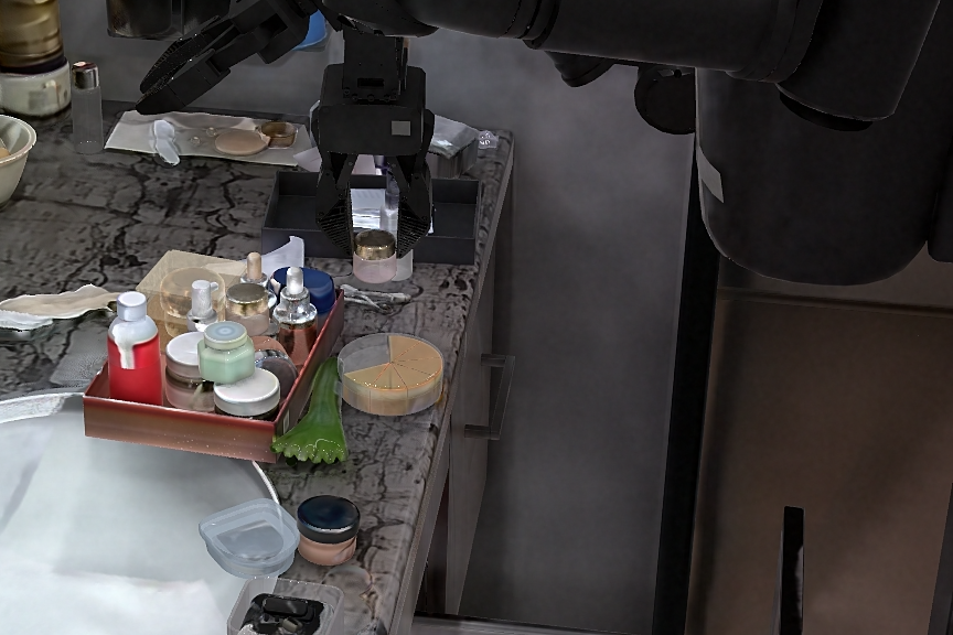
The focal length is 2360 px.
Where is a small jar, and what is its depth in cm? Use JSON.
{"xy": [381, 276], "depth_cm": 191.1}
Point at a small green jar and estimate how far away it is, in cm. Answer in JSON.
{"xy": [215, 370], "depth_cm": 183.0}
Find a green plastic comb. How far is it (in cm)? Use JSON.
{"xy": [325, 410], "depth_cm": 185.9}
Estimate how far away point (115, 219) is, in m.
2.176
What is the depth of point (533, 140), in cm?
235.5
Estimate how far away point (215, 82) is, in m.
2.078
